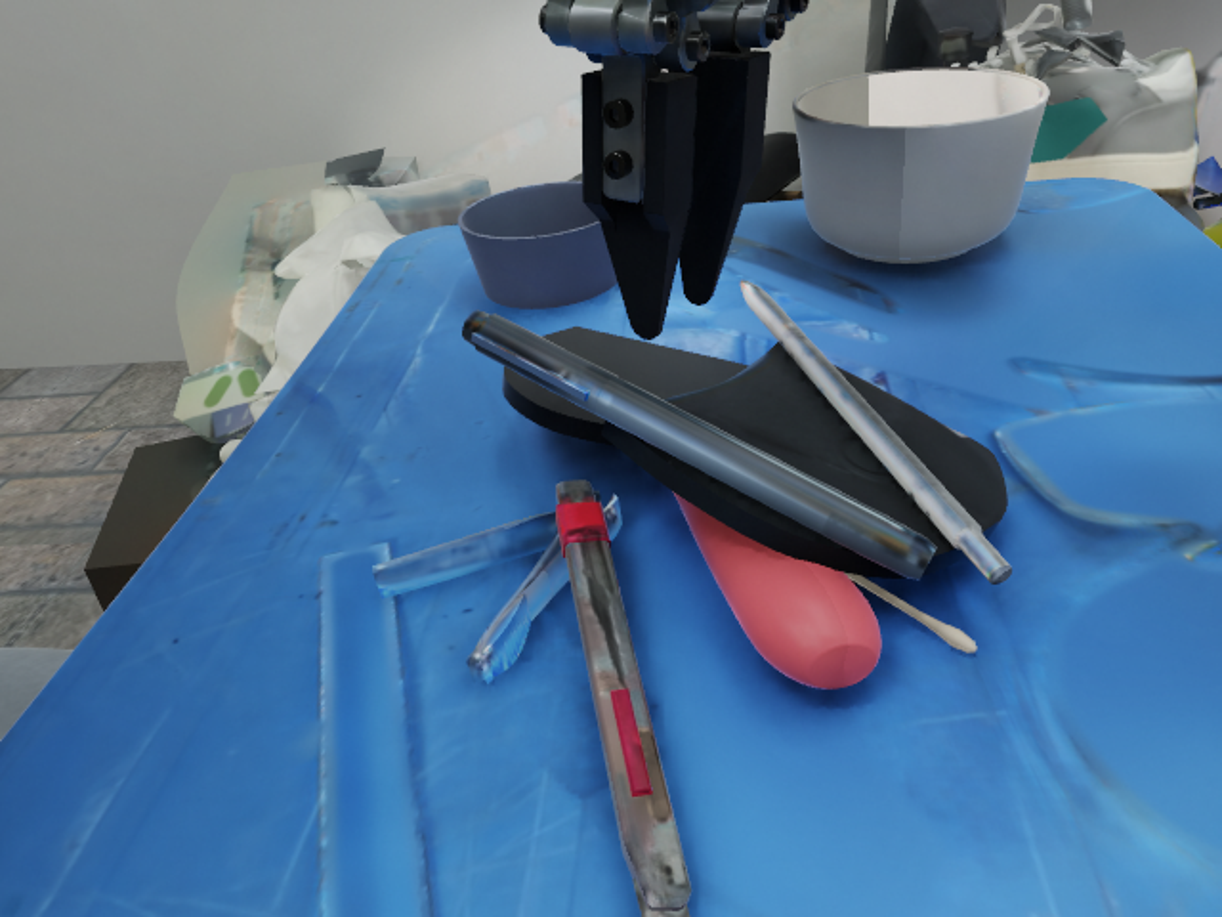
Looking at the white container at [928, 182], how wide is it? The span of the white container at [928, 182] from edge to edge is 97 mm.
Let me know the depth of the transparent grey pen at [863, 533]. From where the picture was taken, the transparent grey pen at [863, 533] is about 214 mm away.
